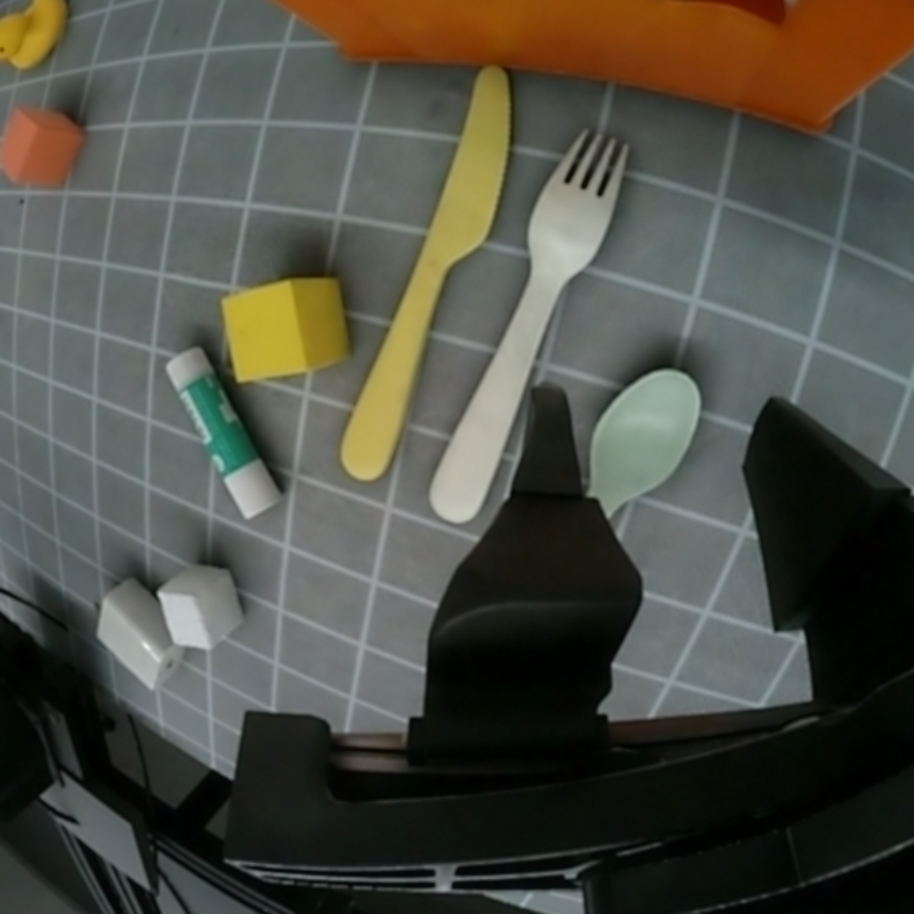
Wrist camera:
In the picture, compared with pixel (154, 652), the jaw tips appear higher.
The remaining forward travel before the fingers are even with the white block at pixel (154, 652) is 4.3 cm.
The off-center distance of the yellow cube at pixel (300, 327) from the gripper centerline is 10.0 cm left.
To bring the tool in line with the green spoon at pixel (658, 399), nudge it right.
